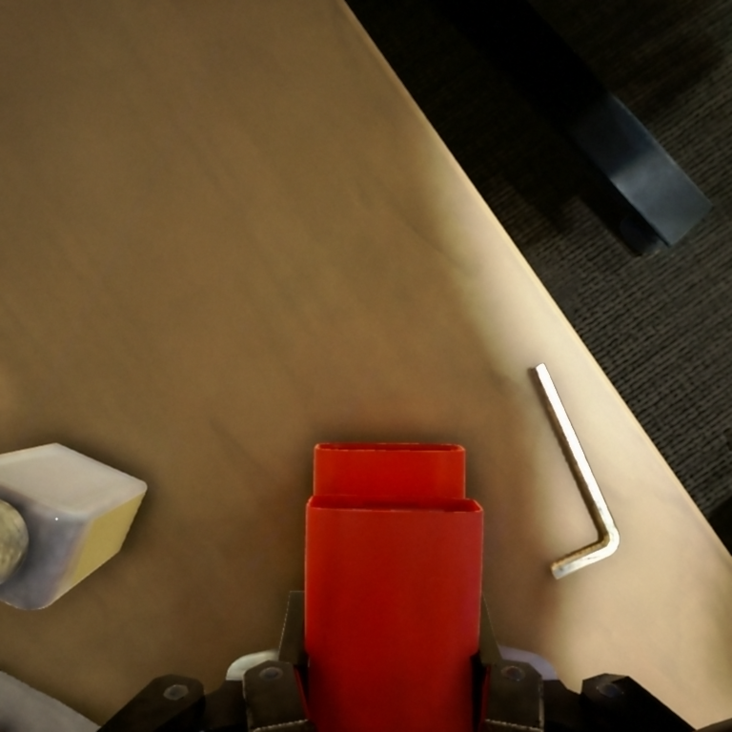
Give me the range from the camera to the red case near 337,459. Give it in centimetres. Answer: ~18.2 cm
Camera distance of point 315,45? Give it in centimetres. Answer: ~20.9 cm
Distance, the red case near 337,459 to point 119,250? Give it in centimetres. Answer: ~9.1 cm
